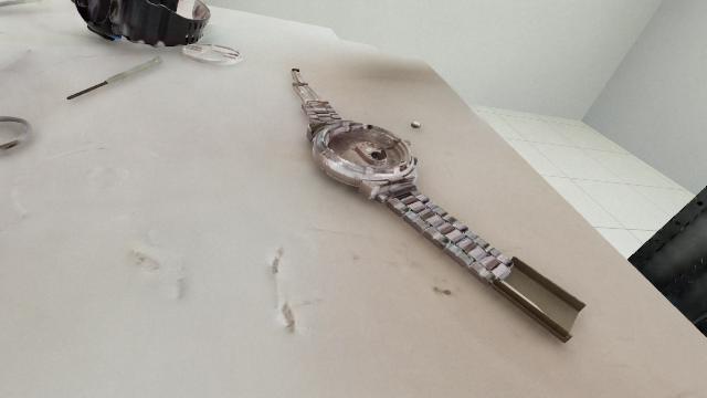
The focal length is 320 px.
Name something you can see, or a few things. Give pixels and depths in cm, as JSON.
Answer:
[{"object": "silver watch", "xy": [378, 158], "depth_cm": 15.4}, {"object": "translucent plastic ring", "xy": [198, 49], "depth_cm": 23.3}]

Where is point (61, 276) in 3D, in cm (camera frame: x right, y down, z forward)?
(-7.7, 2.0, 8.3)

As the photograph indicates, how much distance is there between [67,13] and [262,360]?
32.3 cm

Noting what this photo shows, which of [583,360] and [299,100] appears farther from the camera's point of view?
[299,100]

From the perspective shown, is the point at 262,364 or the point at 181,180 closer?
the point at 262,364

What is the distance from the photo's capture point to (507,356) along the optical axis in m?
0.090

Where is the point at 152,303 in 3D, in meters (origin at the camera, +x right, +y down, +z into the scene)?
(-0.052, 0.027, 0.082)

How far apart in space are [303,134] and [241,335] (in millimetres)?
113

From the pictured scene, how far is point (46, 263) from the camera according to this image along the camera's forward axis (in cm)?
8.5

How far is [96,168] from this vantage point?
0.386 ft

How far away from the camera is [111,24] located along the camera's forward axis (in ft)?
0.672

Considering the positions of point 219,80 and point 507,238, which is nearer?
point 507,238

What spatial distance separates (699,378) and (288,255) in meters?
0.133

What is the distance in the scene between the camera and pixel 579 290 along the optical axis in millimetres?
117

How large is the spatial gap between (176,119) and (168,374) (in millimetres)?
124

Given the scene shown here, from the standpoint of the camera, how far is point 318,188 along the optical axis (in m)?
0.135

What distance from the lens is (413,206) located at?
132mm

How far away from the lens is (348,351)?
8.3cm
